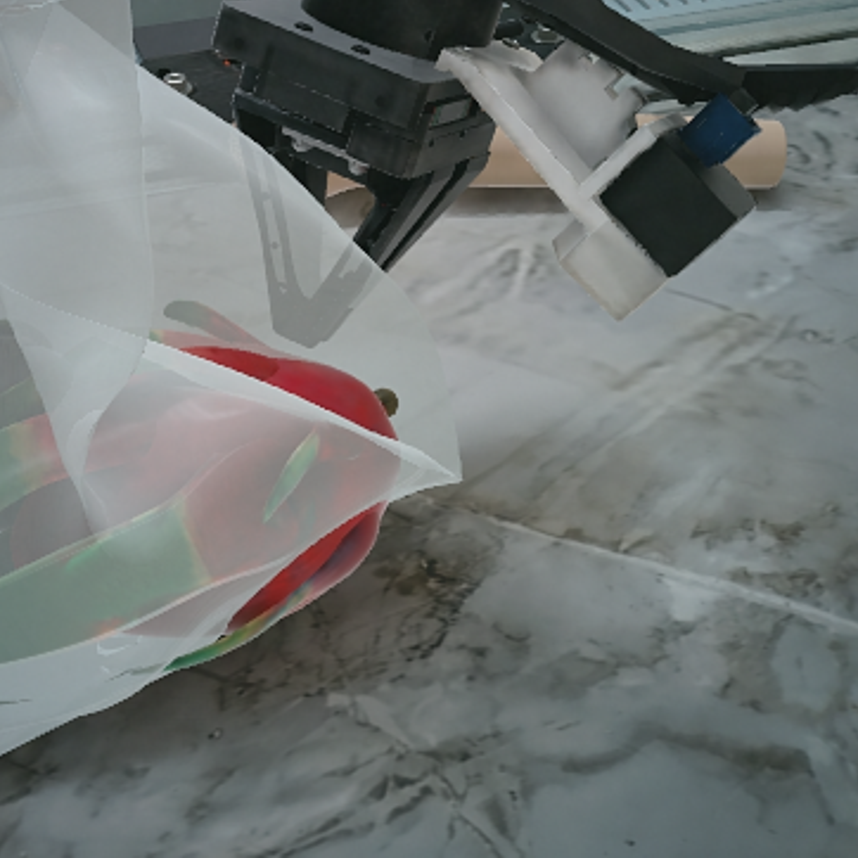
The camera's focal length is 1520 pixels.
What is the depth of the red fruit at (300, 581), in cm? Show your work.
True span ≈ 6.8 cm
Edge pixels: (186, 668), (379, 523)
Span in the image = √((379 - 186)² + (668 - 523)²) = 241 px
Distance from the camera = focal length · true span / span in the image = 1520 · 6.8 / 241 = 42.9 cm
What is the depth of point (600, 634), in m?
0.465
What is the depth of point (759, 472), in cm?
52.2
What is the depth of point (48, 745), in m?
0.430
